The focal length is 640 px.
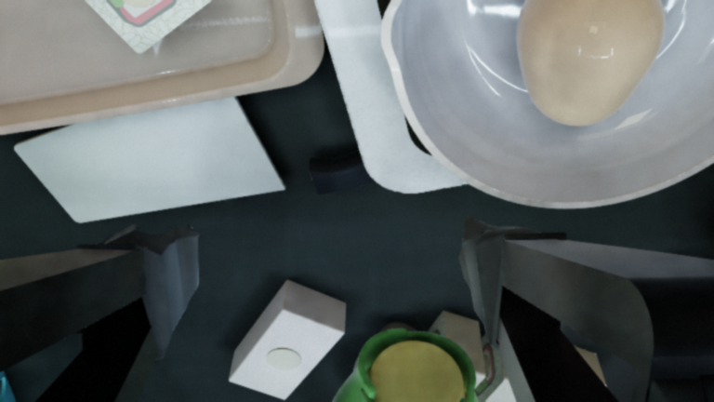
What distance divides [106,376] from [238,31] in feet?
0.533

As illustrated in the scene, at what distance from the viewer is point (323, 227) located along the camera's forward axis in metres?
0.312

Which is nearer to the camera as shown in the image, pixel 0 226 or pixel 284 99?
pixel 284 99

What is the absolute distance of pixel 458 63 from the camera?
8.25 inches

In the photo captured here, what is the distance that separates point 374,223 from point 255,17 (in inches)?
4.55

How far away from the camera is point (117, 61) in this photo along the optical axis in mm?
254

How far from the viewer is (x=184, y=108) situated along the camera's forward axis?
0.860ft

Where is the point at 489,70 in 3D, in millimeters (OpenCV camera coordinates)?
(44, -43, 212)

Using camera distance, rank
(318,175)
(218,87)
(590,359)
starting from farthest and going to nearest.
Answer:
1. (590,359)
2. (318,175)
3. (218,87)

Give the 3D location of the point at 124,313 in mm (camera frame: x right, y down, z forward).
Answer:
(-46, 22, 127)

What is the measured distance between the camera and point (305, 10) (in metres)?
0.229

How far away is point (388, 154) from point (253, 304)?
150mm

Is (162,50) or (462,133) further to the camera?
(162,50)

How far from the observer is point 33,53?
0.253m

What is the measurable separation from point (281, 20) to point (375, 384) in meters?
0.135

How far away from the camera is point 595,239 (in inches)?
12.32

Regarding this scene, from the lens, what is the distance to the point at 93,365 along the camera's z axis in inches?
4.57
